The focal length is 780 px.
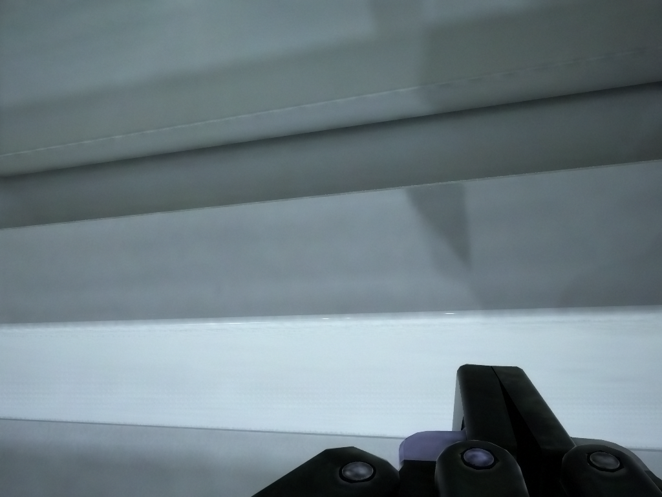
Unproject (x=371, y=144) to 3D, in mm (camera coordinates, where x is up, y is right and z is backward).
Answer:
(35, 14, -263)

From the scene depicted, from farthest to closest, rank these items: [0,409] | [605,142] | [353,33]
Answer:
[0,409] > [353,33] > [605,142]

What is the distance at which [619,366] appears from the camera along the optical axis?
0.250 m

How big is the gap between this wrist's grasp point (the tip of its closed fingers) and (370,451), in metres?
0.729

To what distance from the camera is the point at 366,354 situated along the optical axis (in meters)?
0.263

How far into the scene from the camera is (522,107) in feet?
0.793

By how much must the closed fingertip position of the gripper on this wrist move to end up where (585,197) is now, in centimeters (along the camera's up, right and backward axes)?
(4.6, 2.8, -2.2)

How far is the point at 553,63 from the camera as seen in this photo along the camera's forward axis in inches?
8.61

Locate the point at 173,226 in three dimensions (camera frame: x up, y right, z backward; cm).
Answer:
(0.7, -4.9, -24.4)

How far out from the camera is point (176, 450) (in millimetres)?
985

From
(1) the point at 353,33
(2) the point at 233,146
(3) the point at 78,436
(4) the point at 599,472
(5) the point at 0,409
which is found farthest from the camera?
(3) the point at 78,436

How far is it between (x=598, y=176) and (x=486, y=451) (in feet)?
0.302

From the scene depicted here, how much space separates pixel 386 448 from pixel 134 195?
0.623 meters

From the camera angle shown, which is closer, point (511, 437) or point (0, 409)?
point (511, 437)

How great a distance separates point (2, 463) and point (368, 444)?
569mm

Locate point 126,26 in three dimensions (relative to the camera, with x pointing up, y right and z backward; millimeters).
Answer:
(86, -80, -304)

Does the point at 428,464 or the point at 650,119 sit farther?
the point at 650,119

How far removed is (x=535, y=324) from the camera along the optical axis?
193mm

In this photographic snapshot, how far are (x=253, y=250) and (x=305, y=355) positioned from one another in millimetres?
61

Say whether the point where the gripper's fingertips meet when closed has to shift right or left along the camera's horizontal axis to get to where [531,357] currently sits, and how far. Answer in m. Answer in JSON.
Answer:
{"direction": "right", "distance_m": 0.030}

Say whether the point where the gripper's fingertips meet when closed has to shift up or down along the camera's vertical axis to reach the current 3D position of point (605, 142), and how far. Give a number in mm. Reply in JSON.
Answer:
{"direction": "up", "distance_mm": 64}

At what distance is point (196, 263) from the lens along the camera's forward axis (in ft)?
0.775

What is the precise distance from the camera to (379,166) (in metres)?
0.259

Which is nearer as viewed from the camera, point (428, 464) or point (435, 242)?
point (428, 464)

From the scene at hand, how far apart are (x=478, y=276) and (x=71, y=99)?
0.622 ft

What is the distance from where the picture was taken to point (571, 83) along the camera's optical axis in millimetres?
227

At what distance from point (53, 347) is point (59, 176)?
0.242 ft
